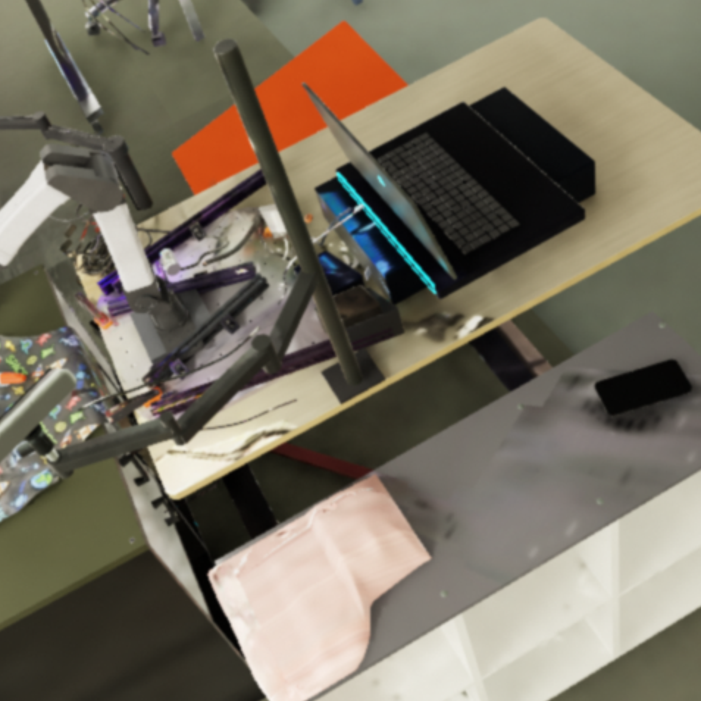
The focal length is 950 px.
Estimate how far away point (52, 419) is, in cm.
176.2
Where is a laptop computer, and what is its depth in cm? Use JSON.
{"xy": [443, 218], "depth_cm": 170.1}
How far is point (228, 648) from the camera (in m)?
1.883
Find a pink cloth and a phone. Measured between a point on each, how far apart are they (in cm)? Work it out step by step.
Pink cloth: pixel (274, 617), depth ≈ 153.2 cm
Phone: pixel (667, 384), depth ≈ 162.4 cm
Offset in the image plane ≈ 76.8 cm
Depth offset = 162.4 − 153.2 = 9.2 cm
Distance = √(offset in the image plane² + depth offset²) = √(76.8² + 9.2²) = 77.3 cm
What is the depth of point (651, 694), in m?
1.903
